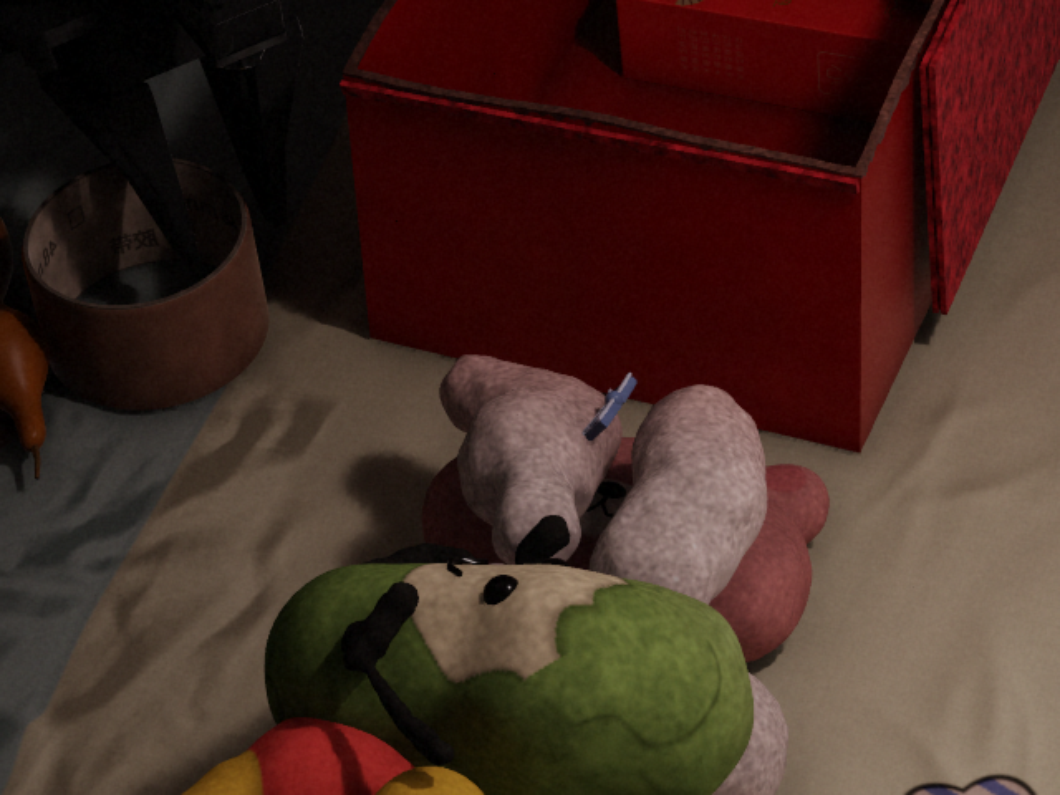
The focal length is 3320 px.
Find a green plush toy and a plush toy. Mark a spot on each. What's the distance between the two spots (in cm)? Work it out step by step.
Green plush toy: at (491, 645), depth ≈ 89.4 cm
Plush toy: at (719, 514), depth ≈ 97.2 cm
Difference in the image plane ≈ 7.3 cm
Depth difference = 97.2 - 89.4 = 7.8 cm
Distance = √(difference in the image plane² + depth difference²) = √(7.3² + 7.8²) = 10.7 cm
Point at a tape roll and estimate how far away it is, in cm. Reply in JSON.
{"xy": [121, 361], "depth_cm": 112.8}
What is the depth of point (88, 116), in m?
1.11
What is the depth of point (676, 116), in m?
1.23
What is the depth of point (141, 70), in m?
1.10
